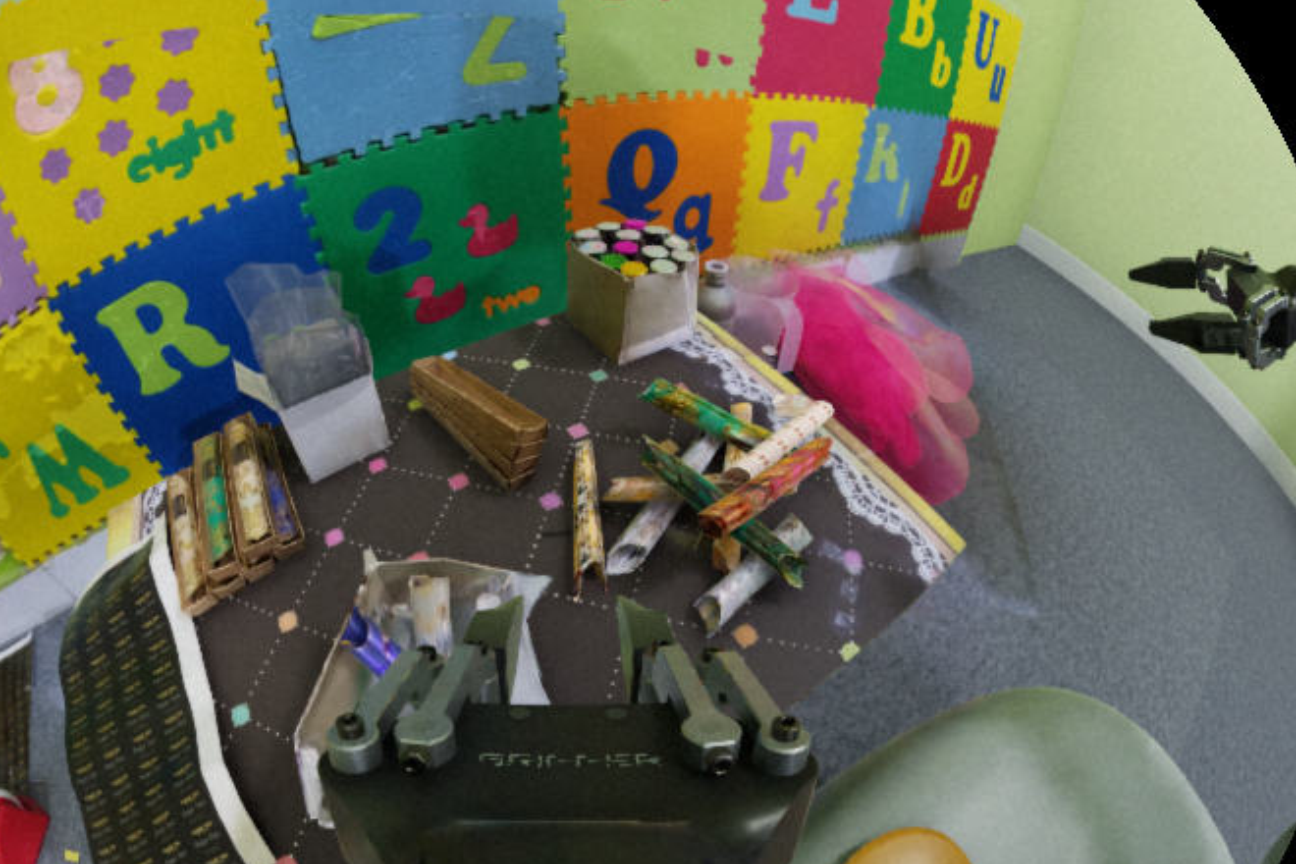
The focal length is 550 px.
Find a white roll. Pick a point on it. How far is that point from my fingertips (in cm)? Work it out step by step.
Where the fingertips would meet: at (570, 602), depth ≈ 20.3 cm
White roll: at (631, 554), depth ≈ 33.8 cm
Ahead = object depth − fingertip depth = 33.8 − 20.3 = 13.5 cm
Right of the fingertips ≈ 3.7 cm
Down from the fingertips ≈ -0.4 cm
Distance = √(ahead² + right² + down²) = √(13.5² + 3.7² + (-0.4)²) = 14.0 cm
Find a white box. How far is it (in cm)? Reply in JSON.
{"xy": [321, 442], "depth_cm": 36.3}
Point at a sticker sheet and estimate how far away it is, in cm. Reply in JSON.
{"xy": [2, 672], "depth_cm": 49.9}
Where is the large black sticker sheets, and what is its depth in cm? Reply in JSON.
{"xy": [122, 672], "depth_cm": 27.5}
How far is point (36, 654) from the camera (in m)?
0.528
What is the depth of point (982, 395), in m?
0.817
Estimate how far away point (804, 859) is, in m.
0.229
